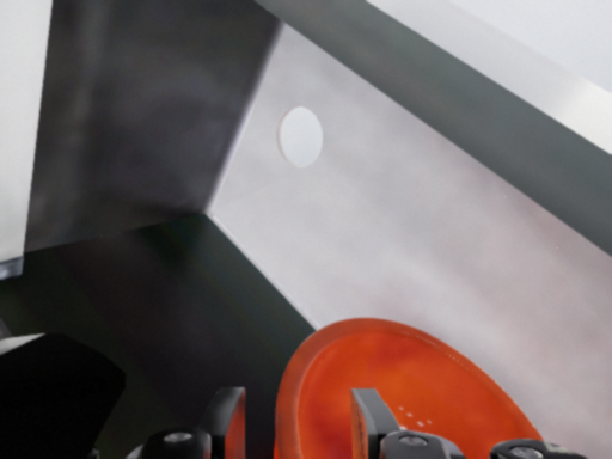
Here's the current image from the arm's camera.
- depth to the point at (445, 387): 0.198 metres
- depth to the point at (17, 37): 0.139 metres
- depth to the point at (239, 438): 0.120 metres
